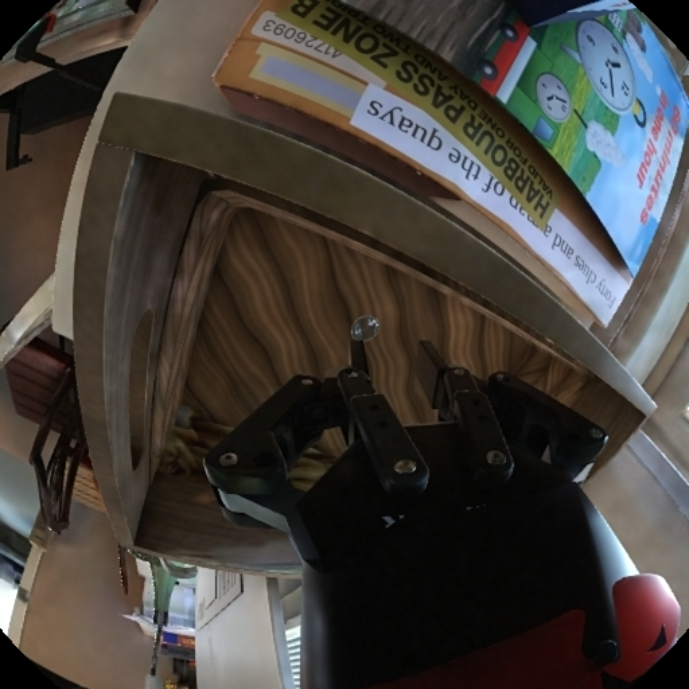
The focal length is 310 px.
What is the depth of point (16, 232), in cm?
83.0
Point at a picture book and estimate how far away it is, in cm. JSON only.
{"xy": [591, 124], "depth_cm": 9.6}
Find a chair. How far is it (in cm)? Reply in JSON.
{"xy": [45, 366], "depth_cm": 77.6}
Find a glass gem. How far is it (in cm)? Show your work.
Location: (359, 327)
Endpoints: (351, 329), (379, 329)
Apparent size = 379 - 351 = 28 px
Physical size ~ 1.8 cm
Depth = focal length * physical size / apparent size = 310 * 1.8 / 28 = 19.9 cm
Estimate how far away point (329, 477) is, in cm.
7.7
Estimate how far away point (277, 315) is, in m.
0.182
